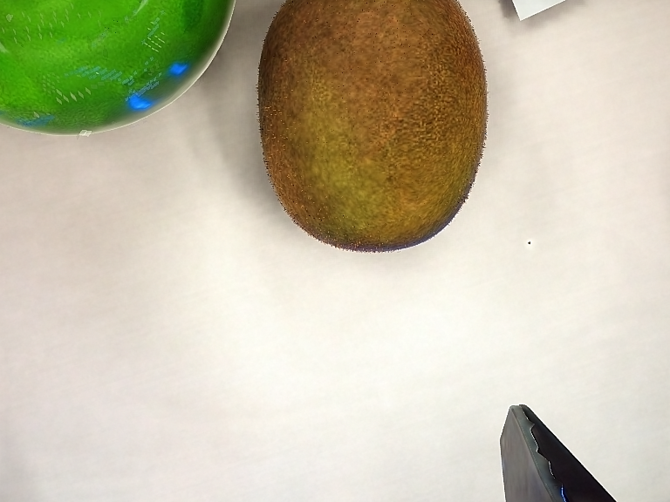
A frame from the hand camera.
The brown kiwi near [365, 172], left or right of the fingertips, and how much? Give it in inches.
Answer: Right 1.0in
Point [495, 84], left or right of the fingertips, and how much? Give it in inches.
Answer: Right 2.7in
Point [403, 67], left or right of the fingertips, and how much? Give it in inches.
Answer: Right 1.3in
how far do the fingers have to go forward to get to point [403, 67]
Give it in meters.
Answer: About 0.078m
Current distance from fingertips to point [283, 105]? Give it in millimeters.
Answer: About 84mm
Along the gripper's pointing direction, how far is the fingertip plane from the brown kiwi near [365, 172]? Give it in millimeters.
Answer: About 68mm
